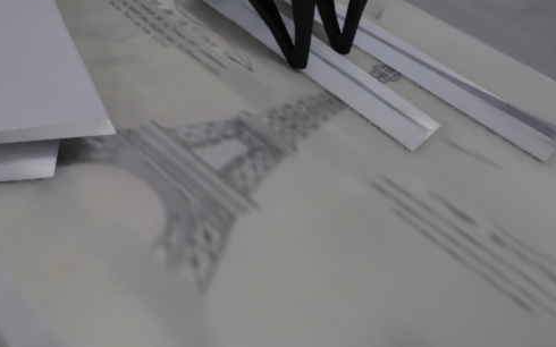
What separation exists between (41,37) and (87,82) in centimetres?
5.3

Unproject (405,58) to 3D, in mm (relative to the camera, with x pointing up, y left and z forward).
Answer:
(93, -103, 513)

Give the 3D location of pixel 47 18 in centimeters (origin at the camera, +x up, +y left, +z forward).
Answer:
(9.9, 14.7, 39.3)

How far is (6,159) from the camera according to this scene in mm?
325

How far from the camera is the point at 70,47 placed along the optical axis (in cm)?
37.4

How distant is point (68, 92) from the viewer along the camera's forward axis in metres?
0.34

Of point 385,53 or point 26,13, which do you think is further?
point 385,53

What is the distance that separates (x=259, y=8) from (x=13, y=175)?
220mm

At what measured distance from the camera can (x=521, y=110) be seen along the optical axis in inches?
18.88

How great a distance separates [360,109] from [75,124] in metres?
0.21

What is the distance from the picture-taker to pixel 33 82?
338mm

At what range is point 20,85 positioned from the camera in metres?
0.33

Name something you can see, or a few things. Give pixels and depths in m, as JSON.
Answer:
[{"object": "folded paper strip", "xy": [382, 110], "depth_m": 0.452}]

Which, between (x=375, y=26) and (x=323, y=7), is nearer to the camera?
(x=323, y=7)

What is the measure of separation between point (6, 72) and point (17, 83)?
0.041 feet

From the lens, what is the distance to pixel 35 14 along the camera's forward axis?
394mm

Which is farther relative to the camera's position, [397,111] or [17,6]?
[397,111]

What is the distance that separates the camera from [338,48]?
50.3 cm
